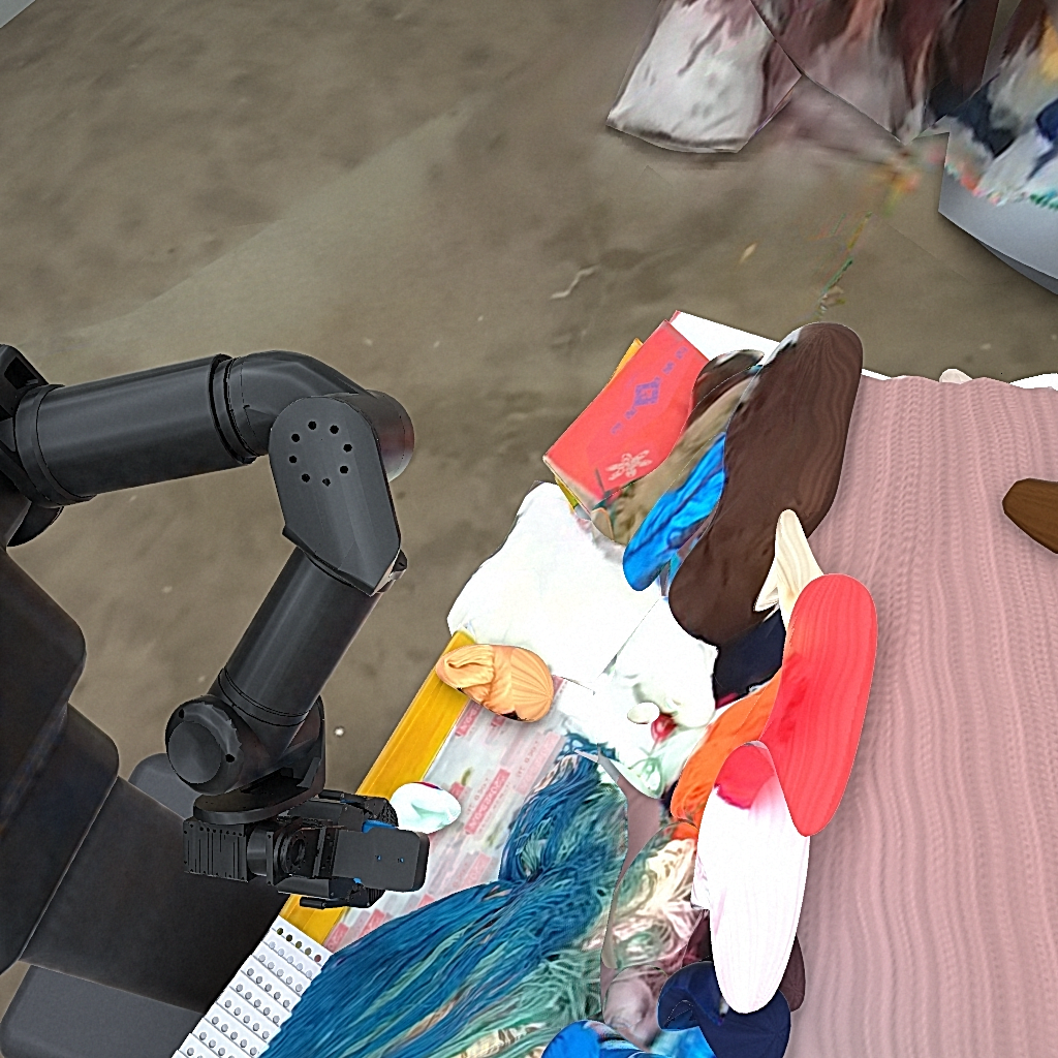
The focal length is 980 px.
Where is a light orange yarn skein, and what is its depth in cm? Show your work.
Position in the image: (511, 671)
Opposite edges: (451, 651), (552, 701)
Apparent span = √((552 − 451)² + (701 − 651)²) = 113 px
Physical span ≈ 13.9 cm
Distance = focal length × physical span / apparent span = 980 × 13.9 / 113 = 120.5 cm
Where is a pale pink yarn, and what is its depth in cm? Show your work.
Position in the image: (755, 873)
Opposite edges: (732, 1009), (766, 747)
Apparent span = √((766 − 732)² + (1009 − 747)²) = 264 px
Physical span ≈ 21.6 cm
Distance = focal length × physical span / apparent span = 980 × 21.6 / 264 = 80.2 cm
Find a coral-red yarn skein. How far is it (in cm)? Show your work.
Position in the image: (831, 681)
Opposite edges: (777, 693), (864, 716)
Apparent span = √((864 − 777)² + (716 − 693)²) = 90 px
Physical span ≈ 8.2 cm
Distance = focal length × physical span / apparent span = 980 × 8.2 / 90 = 89.3 cm
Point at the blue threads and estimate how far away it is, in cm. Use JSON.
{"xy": [498, 930], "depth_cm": 95.8}
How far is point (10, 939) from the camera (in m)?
0.83
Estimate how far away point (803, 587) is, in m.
0.98
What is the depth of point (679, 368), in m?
1.37
